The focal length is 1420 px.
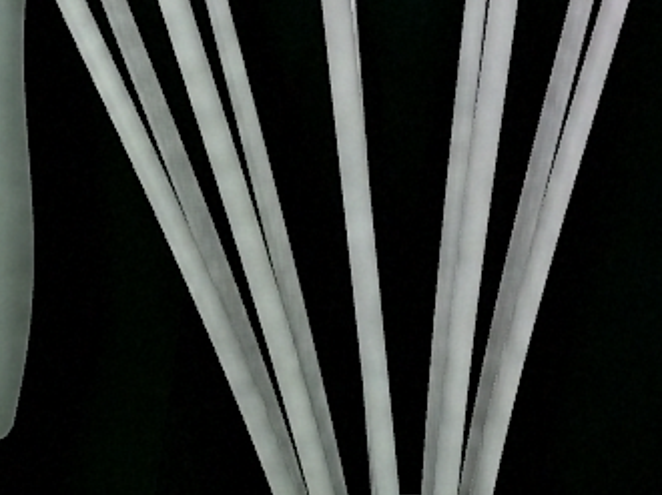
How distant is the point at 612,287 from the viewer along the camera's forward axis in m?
0.117

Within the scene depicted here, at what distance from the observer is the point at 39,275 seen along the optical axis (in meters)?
0.131

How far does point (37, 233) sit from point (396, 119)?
35mm

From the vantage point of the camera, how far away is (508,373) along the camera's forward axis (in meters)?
0.100

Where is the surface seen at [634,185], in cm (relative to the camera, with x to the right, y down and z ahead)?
(2.5, -0.5, 11.6)

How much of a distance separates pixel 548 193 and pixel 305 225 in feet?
0.109

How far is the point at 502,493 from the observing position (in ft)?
0.399

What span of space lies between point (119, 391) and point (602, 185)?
47 millimetres

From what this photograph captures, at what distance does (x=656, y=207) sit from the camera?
0.380ft

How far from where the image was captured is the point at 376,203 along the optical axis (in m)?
0.122

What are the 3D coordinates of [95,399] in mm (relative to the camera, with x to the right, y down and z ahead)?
(-21, 14, 131)

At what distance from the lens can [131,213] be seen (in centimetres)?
12.8

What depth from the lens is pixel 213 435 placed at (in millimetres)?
128

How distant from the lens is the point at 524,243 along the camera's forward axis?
4.15 inches

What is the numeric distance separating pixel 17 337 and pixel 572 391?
46 mm

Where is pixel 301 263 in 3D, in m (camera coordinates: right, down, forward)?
(-0.002, 0.001, 0.124)
